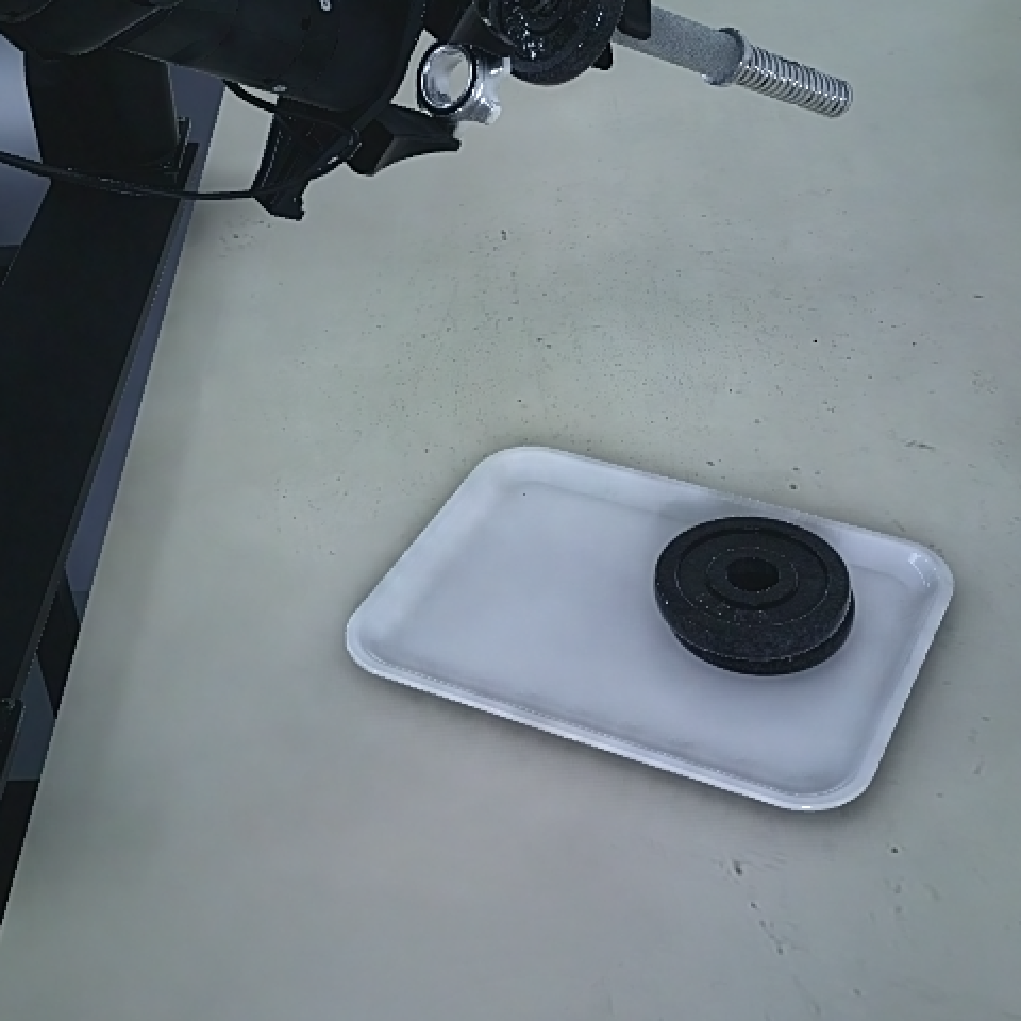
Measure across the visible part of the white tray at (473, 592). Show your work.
Physical span ≈ 26.3 cm
Opposite edges: (419, 536), (908, 694)
Span in pixels = √((908 - 419)² + (694 - 536)²) = 514 px
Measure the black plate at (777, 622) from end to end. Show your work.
Physical span ≈ 9.4 cm
Opposite edges: (653, 588), (850, 588)
Span in pixels = 850 - 653 = 197 px
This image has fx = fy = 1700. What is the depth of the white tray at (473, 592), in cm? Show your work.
Depth = focal length · physical span / span in pixels = 1700 · 26.3 / 514 = 87.0 cm
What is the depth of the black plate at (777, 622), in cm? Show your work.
Depth = focal length · physical span / span in pixels = 1700 · 9.4 / 197 = 81.1 cm
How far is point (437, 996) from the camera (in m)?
0.68
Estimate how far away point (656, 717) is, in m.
0.79
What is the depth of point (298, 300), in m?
1.11
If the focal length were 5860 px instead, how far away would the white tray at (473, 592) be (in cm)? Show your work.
Depth = focal length · physical span / span in pixels = 5860 · 26.3 / 514 = 299.8 cm
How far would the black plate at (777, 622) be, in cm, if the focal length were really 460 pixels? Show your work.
Depth = focal length · physical span / span in pixels = 460 · 9.4 / 197 = 21.9 cm
